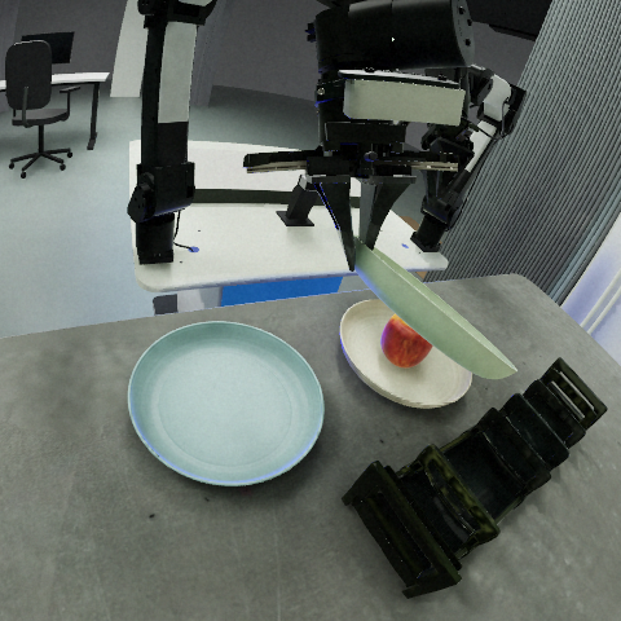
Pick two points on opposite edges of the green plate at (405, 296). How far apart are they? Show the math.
True size ≈ 15.1 cm
Opposite edges: (355, 252), (501, 377)
Size in pixels = √((501 − 355)² + (377 − 252)²) = 192 px
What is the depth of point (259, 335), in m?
0.404
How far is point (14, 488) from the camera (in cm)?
18.3
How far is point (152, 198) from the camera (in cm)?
38.7
